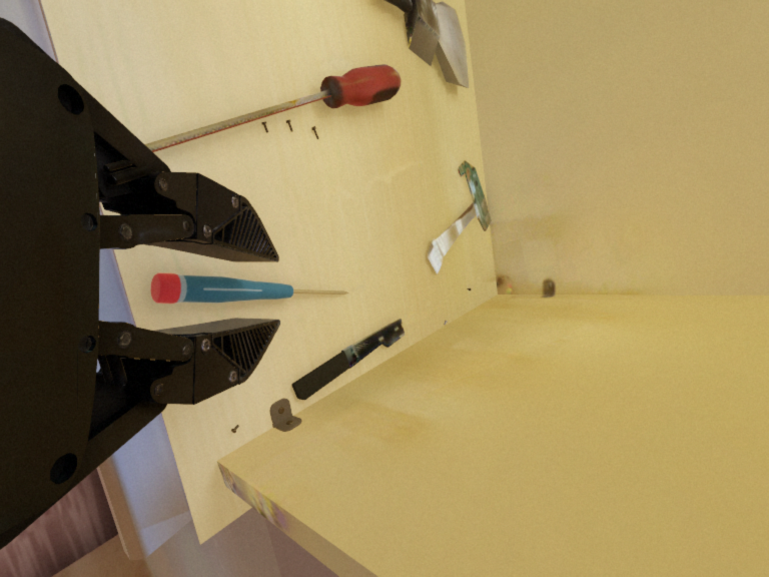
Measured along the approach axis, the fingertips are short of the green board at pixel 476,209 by 0.273 meters.
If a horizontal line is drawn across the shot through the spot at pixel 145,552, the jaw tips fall above it.
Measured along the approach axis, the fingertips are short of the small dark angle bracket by 0.041 meters.
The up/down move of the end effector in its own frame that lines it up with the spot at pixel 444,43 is 0.263 meters up.
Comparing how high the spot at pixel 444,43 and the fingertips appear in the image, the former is higher.
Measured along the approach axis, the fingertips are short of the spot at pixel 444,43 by 0.182 meters.
